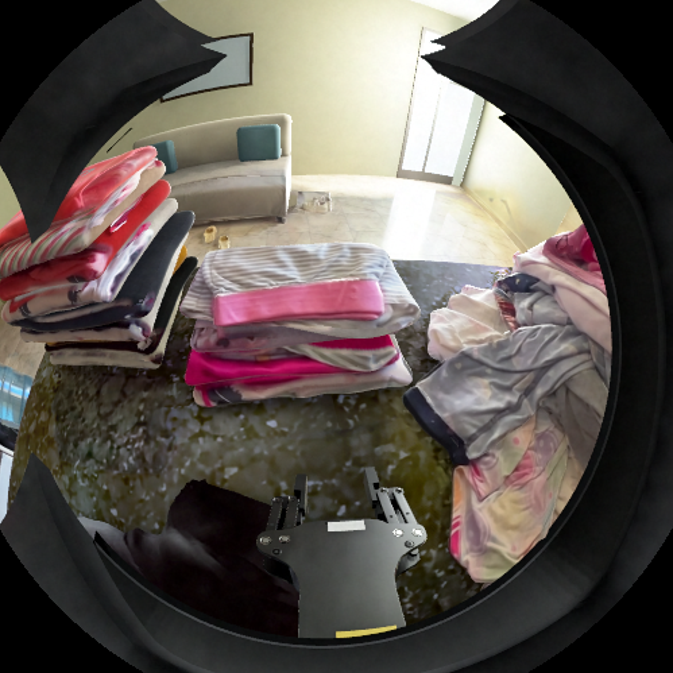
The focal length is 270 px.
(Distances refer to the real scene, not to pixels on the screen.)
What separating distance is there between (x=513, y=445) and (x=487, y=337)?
0.129m

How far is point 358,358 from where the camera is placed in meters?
0.249

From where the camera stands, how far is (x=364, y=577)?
0.280 feet

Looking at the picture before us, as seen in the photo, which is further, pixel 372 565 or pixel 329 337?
pixel 329 337

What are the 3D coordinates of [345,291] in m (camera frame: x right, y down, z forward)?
(0.009, -0.041, 0.245)

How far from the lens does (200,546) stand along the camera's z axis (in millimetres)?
158

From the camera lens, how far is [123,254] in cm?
18.8

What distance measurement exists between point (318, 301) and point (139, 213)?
0.205 metres

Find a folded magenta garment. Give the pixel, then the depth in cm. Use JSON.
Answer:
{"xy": [370, 356], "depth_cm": 25.2}

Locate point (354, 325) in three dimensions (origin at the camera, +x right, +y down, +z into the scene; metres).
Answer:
(0.015, -0.009, 0.225)

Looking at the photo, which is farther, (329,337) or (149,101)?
(329,337)

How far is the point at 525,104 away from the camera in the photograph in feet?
0.030

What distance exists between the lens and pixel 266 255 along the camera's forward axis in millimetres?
279

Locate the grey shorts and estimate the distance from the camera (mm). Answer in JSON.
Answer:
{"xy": [474, 418], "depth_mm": 237}

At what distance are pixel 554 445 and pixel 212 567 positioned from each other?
0.361 metres

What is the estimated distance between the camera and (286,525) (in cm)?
12.7

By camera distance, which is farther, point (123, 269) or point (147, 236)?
point (147, 236)

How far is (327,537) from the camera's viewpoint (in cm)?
11.2

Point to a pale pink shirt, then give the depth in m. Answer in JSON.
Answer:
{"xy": [475, 313], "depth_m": 0.317}

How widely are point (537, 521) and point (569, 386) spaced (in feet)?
0.473
